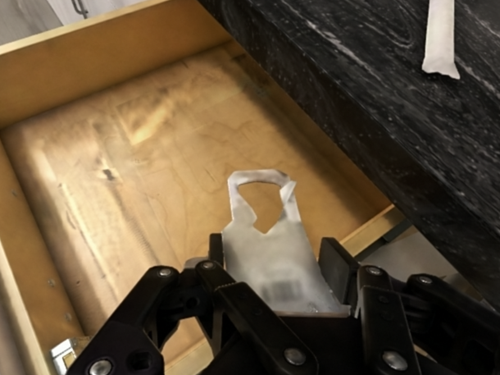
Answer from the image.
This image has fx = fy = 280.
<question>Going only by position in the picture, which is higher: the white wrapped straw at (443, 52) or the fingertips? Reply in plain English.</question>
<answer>In the picture, the white wrapped straw at (443, 52) appears higher than the fingertips.</answer>
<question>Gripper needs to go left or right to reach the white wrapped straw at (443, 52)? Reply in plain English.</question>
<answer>Confirmed: right.</answer>
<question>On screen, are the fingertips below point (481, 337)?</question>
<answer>No.</answer>
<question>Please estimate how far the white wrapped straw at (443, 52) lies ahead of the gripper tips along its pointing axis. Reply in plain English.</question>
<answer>Something like 4.6 centimeters.</answer>
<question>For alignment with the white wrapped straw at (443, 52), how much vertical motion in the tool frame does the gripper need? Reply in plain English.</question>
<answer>11.6 centimeters up in the tool frame.</answer>
